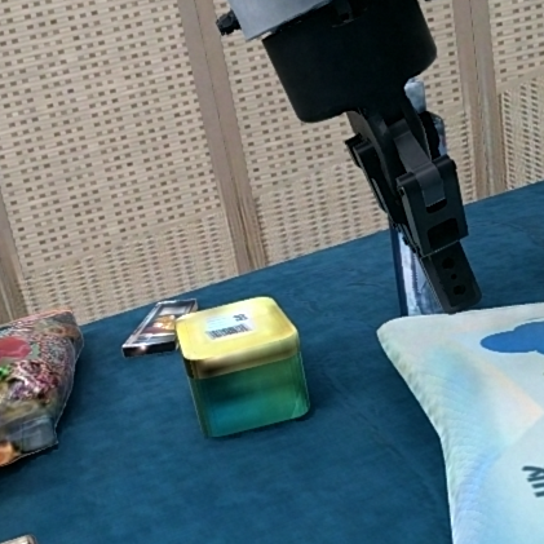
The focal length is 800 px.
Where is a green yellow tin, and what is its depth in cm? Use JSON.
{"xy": [217, 398], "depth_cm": 48.9}
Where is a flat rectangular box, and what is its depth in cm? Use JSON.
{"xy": [158, 331], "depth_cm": 66.1}
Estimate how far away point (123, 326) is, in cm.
71.4
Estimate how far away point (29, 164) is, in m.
1.458
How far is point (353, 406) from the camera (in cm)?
50.6
